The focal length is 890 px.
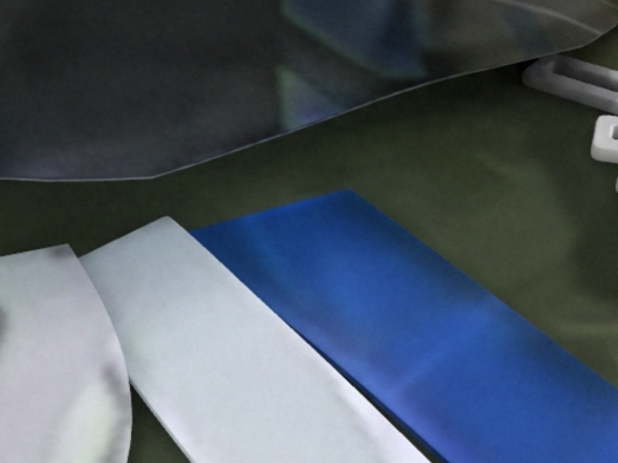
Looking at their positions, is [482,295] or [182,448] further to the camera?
[482,295]

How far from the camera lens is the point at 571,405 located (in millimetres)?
155

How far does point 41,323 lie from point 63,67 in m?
0.054

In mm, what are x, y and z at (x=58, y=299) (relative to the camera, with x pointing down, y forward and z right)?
(13, 176, -49)

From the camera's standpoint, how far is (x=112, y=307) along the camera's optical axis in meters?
0.180

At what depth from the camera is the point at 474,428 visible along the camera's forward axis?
0.152 meters

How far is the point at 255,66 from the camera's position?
197mm

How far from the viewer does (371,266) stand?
0.622 ft

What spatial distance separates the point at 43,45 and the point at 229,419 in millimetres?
90

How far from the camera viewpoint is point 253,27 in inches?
8.03

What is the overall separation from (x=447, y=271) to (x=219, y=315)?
0.049m

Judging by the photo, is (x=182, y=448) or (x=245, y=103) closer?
(x=182, y=448)

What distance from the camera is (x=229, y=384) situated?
16.1 centimetres

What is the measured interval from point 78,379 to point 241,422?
1.17 inches

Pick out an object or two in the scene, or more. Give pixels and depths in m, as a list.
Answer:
- blue fabric strip (427,367): 0.165 m

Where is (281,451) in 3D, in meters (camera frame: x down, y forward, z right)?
(0.037, 0.148, -0.005)

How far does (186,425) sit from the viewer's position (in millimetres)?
154

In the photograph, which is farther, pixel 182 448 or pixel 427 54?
pixel 427 54
